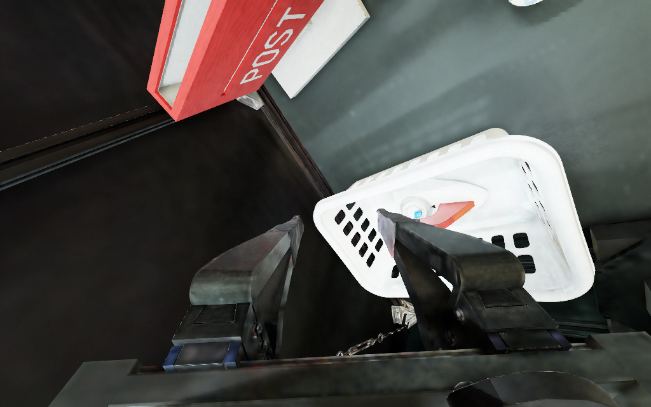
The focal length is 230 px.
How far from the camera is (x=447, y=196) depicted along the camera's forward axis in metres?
0.321

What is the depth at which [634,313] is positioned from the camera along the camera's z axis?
0.292 metres

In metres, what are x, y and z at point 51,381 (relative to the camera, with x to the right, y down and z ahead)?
(-0.219, 0.142, 0.185)

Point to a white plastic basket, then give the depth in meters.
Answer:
(503,151), 0.187 meters

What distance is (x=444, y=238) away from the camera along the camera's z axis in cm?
9.2

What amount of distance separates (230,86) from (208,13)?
0.111 m

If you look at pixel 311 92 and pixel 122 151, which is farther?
pixel 311 92

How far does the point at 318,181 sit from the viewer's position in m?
0.433

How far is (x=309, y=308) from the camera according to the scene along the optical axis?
0.385 m

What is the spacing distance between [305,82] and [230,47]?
152 mm

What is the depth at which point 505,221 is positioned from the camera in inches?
13.06

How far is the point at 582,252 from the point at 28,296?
46.8 centimetres

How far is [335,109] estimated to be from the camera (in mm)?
354

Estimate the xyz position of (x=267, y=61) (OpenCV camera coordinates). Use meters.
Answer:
(-0.069, -0.169, 0.277)

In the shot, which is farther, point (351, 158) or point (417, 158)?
point (351, 158)

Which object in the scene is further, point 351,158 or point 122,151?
point 351,158

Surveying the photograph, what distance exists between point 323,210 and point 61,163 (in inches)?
10.45

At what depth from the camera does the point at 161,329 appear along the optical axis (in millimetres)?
242
